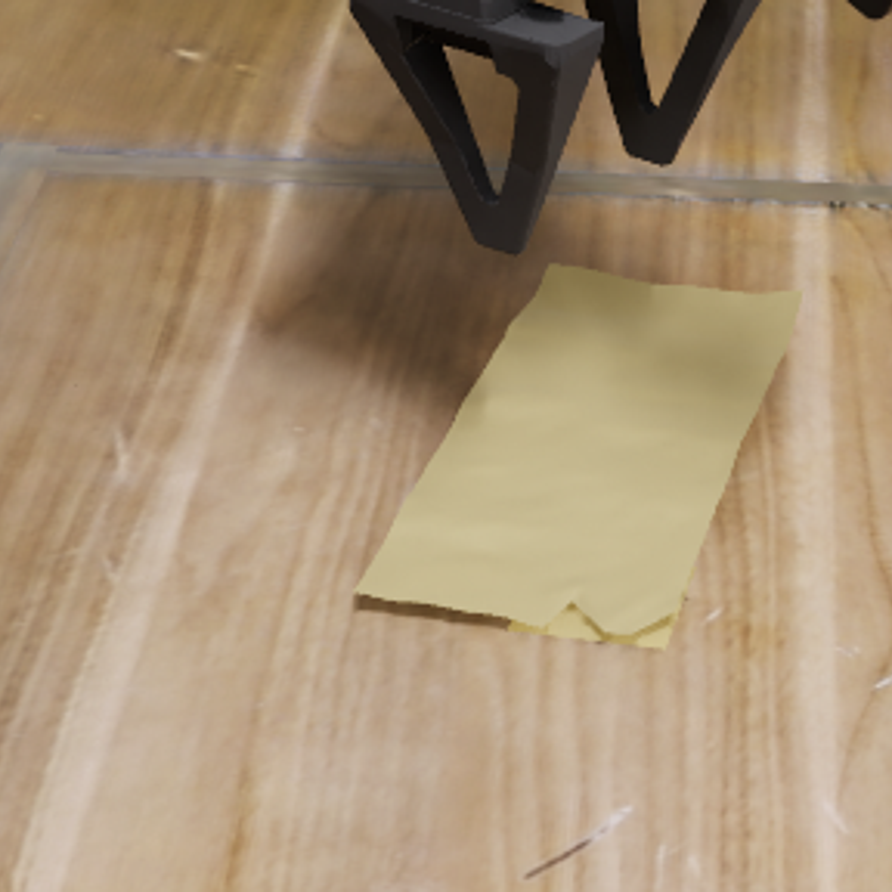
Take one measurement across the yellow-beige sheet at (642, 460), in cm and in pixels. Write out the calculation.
True size ~ 2.8 cm
Edges: (607, 456), (708, 470)
Apparent size = sqrt((708 - 607)**2 + (470 - 456)**2) = 102 px
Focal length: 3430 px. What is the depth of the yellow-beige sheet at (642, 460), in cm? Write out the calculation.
Distance = focal length * true size / apparent size = 3430 * 2.8 / 102 = 94.2 cm
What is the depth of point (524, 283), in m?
1.054
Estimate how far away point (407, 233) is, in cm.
108.2
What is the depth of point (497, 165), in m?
1.132
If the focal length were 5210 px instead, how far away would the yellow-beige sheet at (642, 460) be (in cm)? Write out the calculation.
Distance = focal length * true size / apparent size = 5210 * 2.8 / 102 = 143.0 cm
